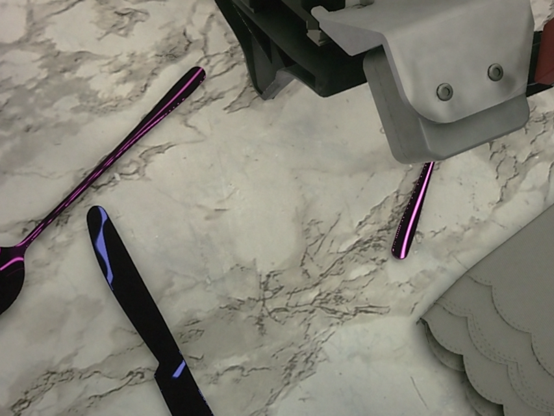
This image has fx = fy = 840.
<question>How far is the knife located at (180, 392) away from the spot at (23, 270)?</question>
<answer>That's roughly 4 inches.</answer>
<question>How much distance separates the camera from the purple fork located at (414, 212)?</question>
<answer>About 20 inches from the camera.</answer>
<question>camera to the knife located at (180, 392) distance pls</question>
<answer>That's 18 inches.</answer>
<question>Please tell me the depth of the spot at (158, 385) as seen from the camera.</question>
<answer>Looks like 18 inches.</answer>
